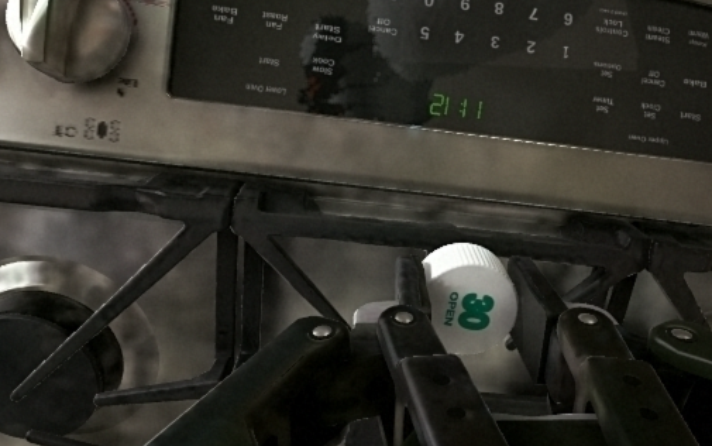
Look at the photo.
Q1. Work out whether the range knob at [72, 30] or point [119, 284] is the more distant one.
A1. Probably point [119, 284].

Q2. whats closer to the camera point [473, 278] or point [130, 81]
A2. The nearer one is point [473, 278].

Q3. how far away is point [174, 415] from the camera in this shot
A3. Depth: 39cm.

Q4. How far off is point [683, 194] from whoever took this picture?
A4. Around 28cm.

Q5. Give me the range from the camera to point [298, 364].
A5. Point [298, 364] sits about 11cm away.

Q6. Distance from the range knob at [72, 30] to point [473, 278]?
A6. Estimated: 22cm.

